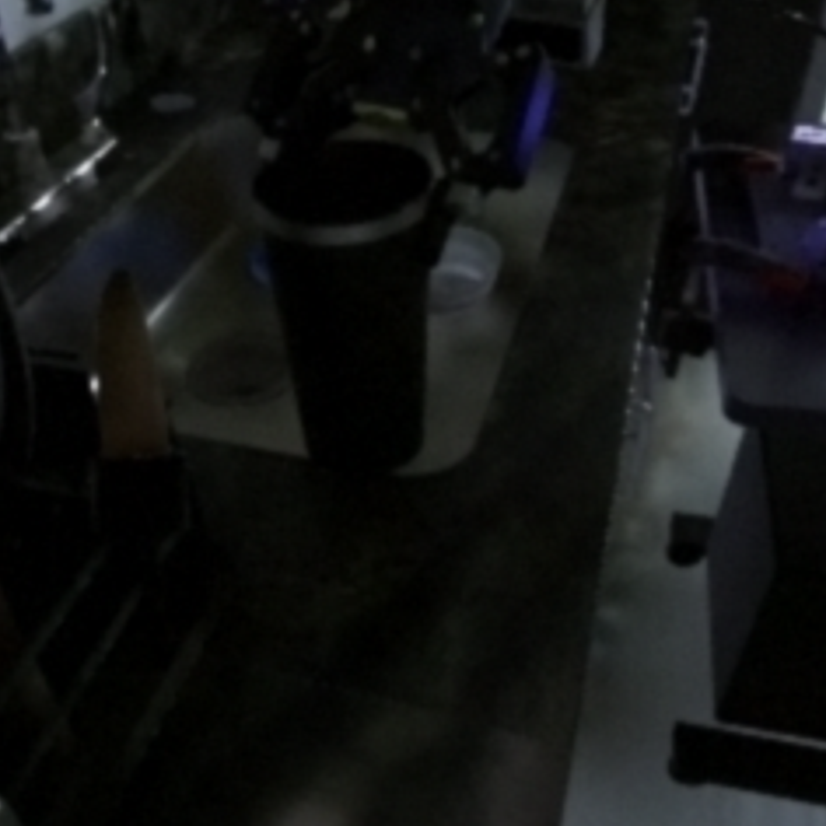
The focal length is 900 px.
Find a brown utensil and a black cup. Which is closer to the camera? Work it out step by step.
Brown utensil: pixel (127, 386), depth ≈ 35.2 cm
Black cup: pixel (362, 369), depth ≈ 45.3 cm
Compare the depths: 35.2 < 45.3
Closer: brown utensil
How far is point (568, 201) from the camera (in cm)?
78.2
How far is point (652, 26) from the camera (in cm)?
110.4
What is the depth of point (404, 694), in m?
0.427
